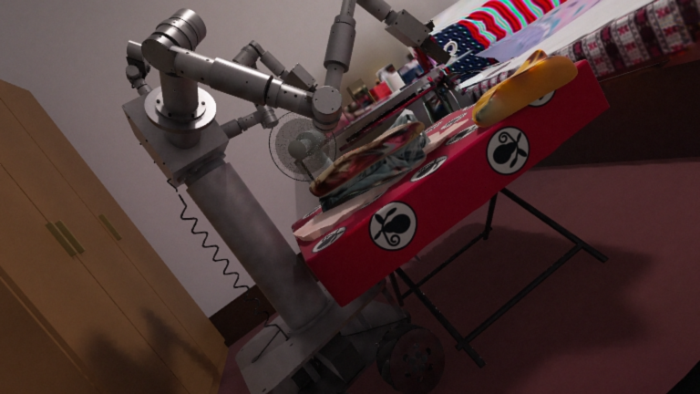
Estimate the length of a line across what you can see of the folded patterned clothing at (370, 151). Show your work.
Physical size ~ 35.0 cm
Edge pixels: (309, 190), (420, 121)
Size in the image = sqrt((420 - 309)**2 + (190 - 121)**2) = 131 px
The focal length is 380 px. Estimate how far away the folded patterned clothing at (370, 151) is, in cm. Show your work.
Depth = focal length * physical size / size in the image = 380 * 35.0 / 131 = 101.5 cm
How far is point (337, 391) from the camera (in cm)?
103.8
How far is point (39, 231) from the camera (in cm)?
146.7
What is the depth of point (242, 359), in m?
1.276
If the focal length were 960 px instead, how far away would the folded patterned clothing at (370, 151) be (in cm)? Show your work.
Depth = focal length * physical size / size in the image = 960 * 35.0 / 131 = 256.5 cm
